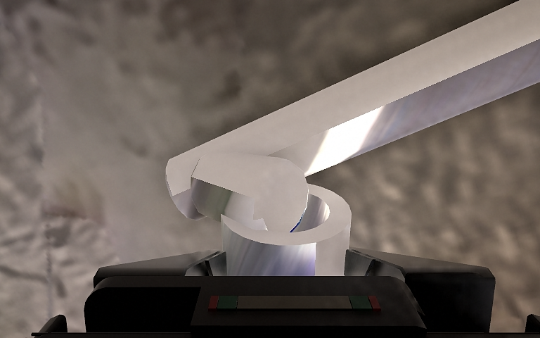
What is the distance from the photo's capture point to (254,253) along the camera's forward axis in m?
0.15

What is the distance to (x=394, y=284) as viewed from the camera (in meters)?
0.10

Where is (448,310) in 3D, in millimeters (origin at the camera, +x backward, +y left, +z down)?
(-109, -41, 32)

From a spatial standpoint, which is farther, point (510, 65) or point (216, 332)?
point (510, 65)

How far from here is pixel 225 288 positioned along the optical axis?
100 millimetres

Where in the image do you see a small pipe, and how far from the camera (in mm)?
[369, 114], 151 mm

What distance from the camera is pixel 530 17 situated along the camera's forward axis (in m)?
0.14

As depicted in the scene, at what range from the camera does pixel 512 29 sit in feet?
0.46

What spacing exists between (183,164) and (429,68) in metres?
0.09

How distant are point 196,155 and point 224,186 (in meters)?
0.02

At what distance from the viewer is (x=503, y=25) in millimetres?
141

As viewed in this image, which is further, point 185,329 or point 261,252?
point 261,252

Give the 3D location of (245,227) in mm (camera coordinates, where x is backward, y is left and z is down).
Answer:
(-151, 8, 19)

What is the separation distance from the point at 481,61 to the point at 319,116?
5.1 cm

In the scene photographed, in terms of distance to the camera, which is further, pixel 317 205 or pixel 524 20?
pixel 317 205

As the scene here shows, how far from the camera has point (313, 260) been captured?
0.15 m

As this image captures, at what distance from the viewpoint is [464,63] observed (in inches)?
5.61
